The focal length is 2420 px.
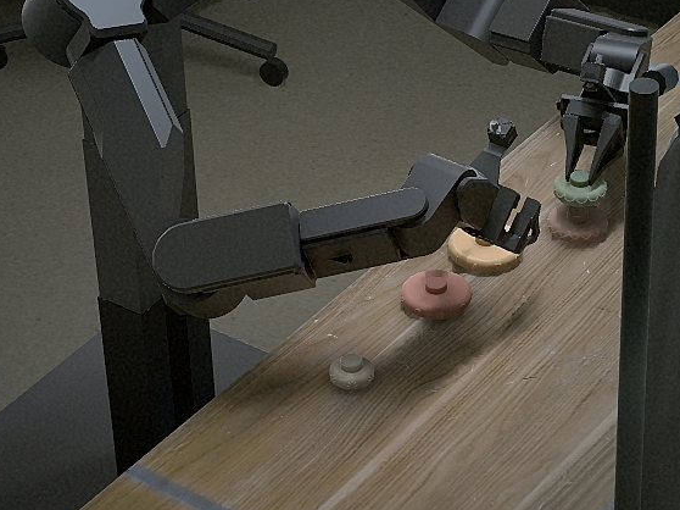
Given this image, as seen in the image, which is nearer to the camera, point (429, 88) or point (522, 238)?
point (522, 238)

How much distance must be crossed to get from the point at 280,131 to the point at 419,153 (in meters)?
0.29

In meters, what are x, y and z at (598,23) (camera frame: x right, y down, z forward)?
(0.336, -0.299, 3.134)

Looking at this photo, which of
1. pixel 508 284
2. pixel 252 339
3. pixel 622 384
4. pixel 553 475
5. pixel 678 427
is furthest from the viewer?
pixel 252 339

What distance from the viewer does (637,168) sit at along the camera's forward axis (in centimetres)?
167.0

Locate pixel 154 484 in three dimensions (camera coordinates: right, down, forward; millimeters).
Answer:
(-206, 254, 2680)

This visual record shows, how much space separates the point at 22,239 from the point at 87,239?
12.2 cm

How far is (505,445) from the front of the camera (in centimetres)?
271.4

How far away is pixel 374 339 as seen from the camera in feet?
9.43

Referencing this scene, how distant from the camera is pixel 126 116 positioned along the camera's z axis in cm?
282.6

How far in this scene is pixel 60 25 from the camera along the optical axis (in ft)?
9.39

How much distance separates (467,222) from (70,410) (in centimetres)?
116.2

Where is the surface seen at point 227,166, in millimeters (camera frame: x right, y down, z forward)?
(-220, -172, 4726)

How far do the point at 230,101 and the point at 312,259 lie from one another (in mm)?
2185

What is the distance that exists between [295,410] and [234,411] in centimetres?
7.0

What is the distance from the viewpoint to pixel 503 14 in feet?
10.63

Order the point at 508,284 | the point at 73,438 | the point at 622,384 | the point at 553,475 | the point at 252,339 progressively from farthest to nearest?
the point at 252,339 > the point at 73,438 > the point at 508,284 > the point at 553,475 > the point at 622,384

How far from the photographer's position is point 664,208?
1.77 m

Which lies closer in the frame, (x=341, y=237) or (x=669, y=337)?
(x=669, y=337)

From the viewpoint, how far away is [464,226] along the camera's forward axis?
282.2 centimetres

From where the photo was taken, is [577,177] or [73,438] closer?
[577,177]

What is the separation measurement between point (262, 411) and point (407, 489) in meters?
0.21

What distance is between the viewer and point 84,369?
384.7cm
